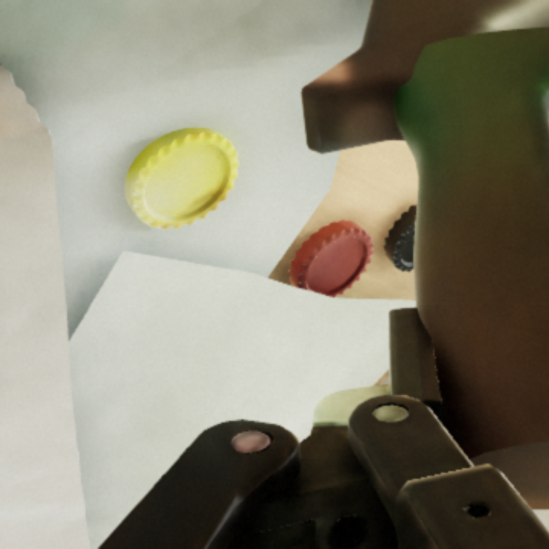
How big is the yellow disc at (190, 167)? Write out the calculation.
Actual size: about 3.2 cm
Edges: (139, 219), (223, 135)
Size in the image = sqrt((223 - 139)^2 + (219 - 135)^2) = 119 px
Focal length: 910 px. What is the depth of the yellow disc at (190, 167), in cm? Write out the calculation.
Distance = focal length * actual size / size in the image = 910 * 3.2 / 119 = 24.5 cm
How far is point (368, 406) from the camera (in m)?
0.126
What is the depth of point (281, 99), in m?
0.250
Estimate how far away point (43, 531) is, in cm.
27.5
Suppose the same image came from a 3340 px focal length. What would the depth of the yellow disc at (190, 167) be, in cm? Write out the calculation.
Distance = focal length * actual size / size in the image = 3340 * 3.2 / 119 = 89.8 cm
